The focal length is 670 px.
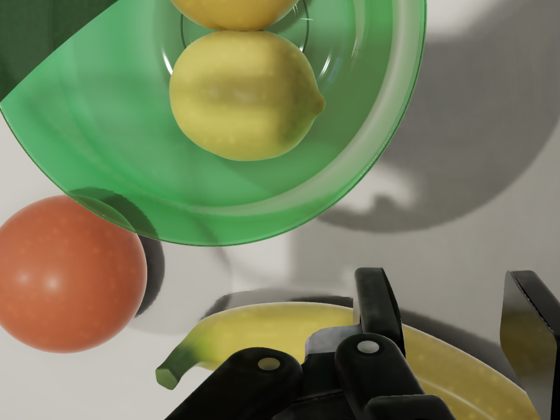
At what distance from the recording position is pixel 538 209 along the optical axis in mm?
300

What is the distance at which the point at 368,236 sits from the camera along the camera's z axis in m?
0.317

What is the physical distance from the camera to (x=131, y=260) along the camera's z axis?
295 mm

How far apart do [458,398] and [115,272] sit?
0.157m

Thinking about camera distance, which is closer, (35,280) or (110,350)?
(35,280)

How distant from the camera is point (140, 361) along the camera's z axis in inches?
14.05

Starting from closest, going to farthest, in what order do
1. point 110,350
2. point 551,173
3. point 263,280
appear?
point 551,173, point 263,280, point 110,350

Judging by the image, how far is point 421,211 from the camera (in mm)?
309

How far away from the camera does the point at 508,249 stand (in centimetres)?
30.7

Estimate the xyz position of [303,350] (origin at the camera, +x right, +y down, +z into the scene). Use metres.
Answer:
(0.010, 0.062, 0.292)

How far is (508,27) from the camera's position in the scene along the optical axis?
281mm

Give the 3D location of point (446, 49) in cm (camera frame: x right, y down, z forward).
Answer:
(7.2, -6.9, 28.8)

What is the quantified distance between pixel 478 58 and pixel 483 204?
6.6cm

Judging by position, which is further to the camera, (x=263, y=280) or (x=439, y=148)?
(x=263, y=280)

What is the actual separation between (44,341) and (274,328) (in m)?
0.097

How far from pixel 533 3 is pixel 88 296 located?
221 mm

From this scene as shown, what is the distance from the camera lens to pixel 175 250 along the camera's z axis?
0.335 m
